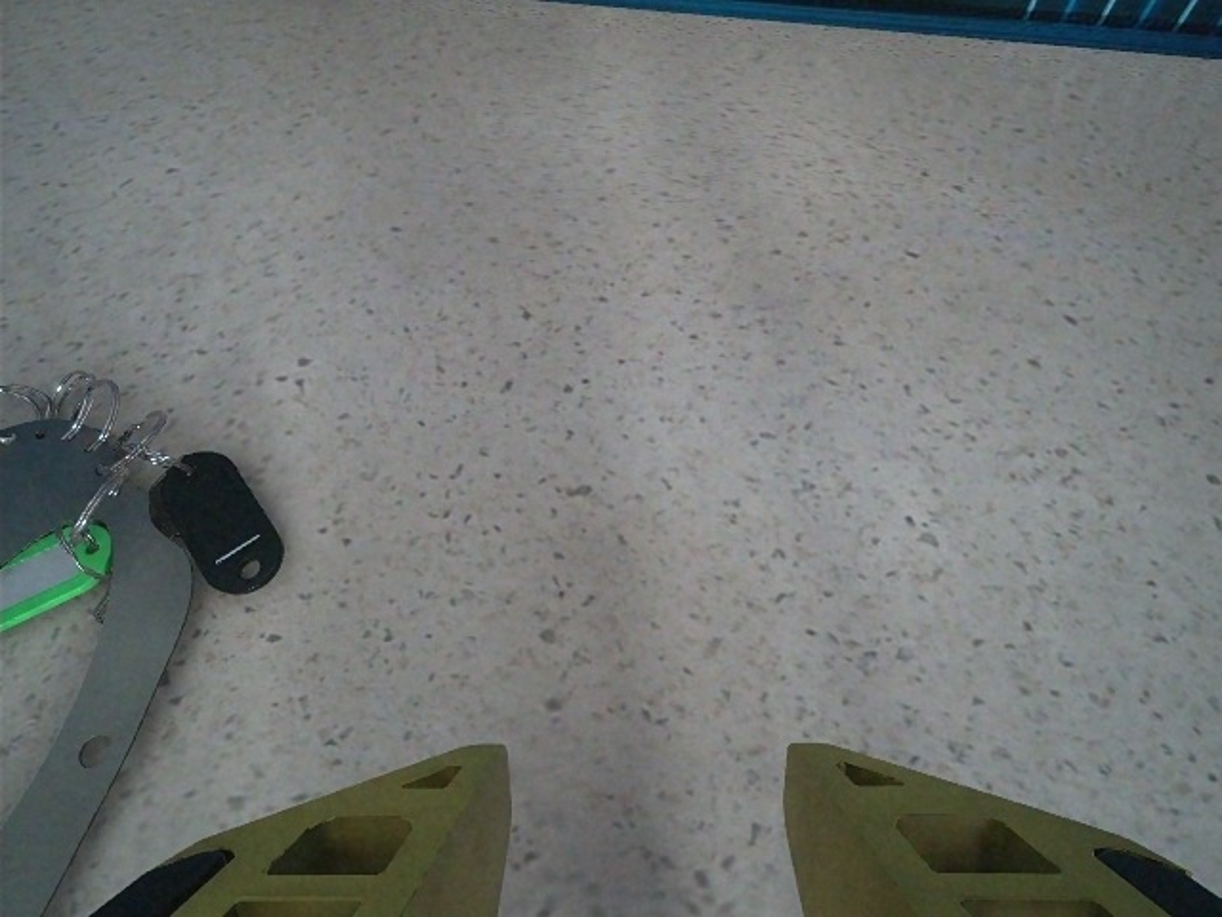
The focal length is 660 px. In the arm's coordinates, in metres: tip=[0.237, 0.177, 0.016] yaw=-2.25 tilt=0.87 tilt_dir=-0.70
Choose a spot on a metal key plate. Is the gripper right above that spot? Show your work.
Metal key plate: pixel (153, 621)
Going straight down, the gripper lands at: (635, 808)
Offset right in the picture ≈ -0.126 m
Offset up in the picture ≈ 0.043 m
Picture right, in the arm's axes = (cos(yaw), sin(yaw)) = (cos(-2.25), sin(-2.25)) = (-0.628, -0.778)
Picture up, in the arm's axes = (-sin(yaw), cos(yaw)) = (0.778, -0.628)
Move = offset right * picture right + offset up * picture up = -0.126 * (-0.628, -0.778) + 0.043 * (0.778, -0.628) = (0.113, 0.071) m
Goal = tip + move = (0.237, 0.177) + (0.113, 0.071) = (0.350, 0.248) m
Distance to move = sqrt(0.113^2 + 0.071^2) = 0.133 m
Lined up (within 0.02 m)? 0.133 >= 0.02, so no
